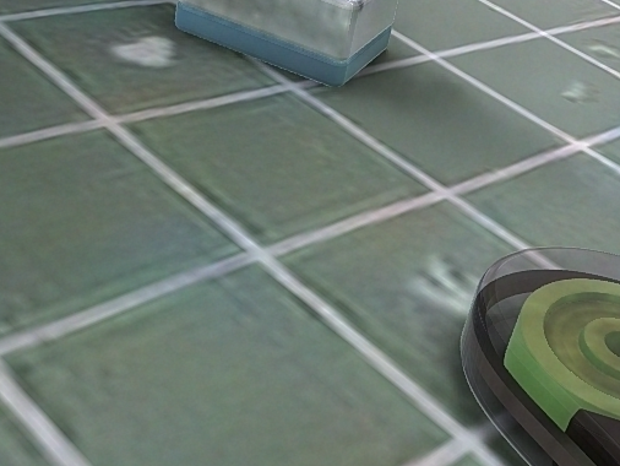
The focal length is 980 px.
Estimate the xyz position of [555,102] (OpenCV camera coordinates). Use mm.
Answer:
(61, -32, 238)

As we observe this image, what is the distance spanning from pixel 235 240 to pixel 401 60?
94 mm

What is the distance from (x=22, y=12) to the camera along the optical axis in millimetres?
227

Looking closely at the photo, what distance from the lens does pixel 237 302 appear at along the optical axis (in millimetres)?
154

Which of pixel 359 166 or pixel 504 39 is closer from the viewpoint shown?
pixel 359 166

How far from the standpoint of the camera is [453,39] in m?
0.26

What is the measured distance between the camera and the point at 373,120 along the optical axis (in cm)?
21.3

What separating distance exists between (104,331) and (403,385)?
4.4 centimetres

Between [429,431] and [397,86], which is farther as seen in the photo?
[397,86]

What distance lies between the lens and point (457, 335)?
0.16 m

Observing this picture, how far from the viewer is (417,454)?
133 millimetres

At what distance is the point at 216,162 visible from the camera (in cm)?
18.7

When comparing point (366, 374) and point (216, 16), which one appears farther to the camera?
point (216, 16)

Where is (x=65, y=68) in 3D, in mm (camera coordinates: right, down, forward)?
(-51, -35, 208)

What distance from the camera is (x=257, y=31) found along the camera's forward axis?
0.735 ft
